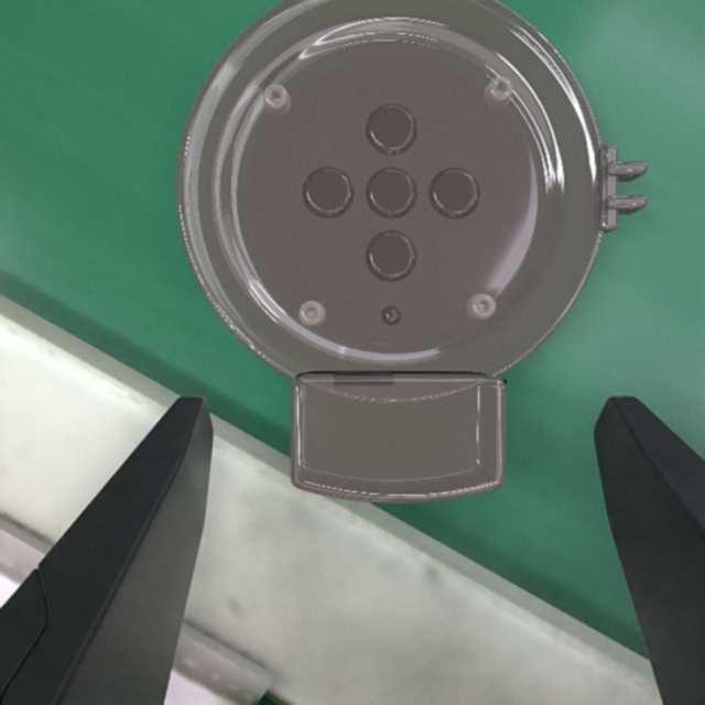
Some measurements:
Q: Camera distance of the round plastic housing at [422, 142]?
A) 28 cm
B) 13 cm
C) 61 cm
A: B
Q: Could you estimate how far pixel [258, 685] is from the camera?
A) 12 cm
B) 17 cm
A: A
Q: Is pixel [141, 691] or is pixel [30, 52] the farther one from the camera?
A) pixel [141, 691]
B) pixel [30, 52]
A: B
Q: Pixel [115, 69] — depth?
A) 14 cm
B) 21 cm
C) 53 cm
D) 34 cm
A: A
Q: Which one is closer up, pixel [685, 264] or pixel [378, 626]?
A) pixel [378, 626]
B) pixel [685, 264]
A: A
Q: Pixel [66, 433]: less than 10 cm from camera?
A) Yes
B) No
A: B
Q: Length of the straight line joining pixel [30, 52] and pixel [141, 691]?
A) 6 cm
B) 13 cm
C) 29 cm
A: B
